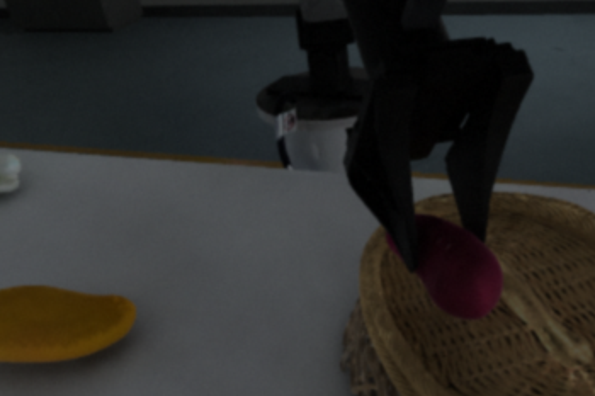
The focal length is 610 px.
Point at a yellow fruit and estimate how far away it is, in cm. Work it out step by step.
Position in the image: (9, 337)
Endpoints: (47, 285), (47, 361)
Apparent size = 361 − 285 = 76 px
Actual size ≈ 6.0 cm
Distance from the camera = focal length × actual size / apparent size = 610 × 6.0 / 76 = 48.2 cm
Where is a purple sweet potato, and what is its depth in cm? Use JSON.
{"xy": [447, 276], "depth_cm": 34.6}
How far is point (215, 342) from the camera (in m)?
0.484
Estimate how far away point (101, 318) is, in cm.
46.5
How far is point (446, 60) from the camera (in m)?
0.328
